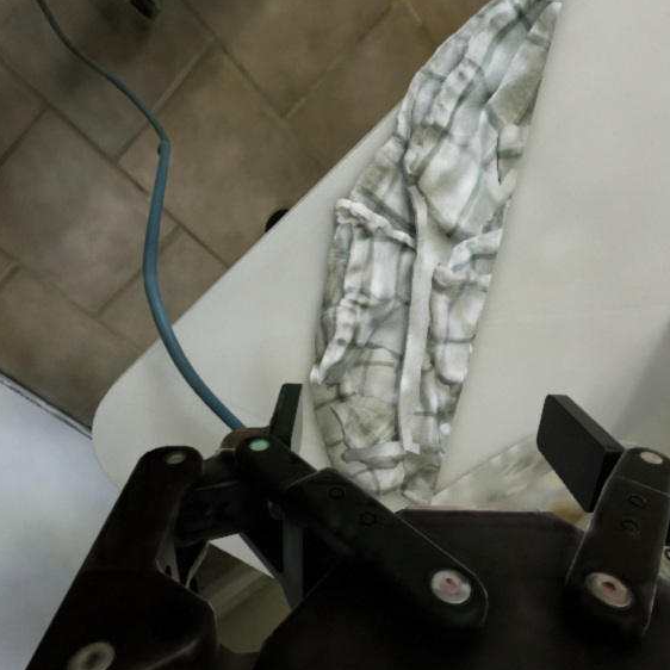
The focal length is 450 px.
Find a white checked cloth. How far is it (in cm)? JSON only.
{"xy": [469, 152], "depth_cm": 26.0}
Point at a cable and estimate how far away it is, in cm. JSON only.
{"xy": [153, 223], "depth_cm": 33.1}
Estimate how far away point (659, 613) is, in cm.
7.4
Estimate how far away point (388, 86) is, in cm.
89.9
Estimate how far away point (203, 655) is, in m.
0.064
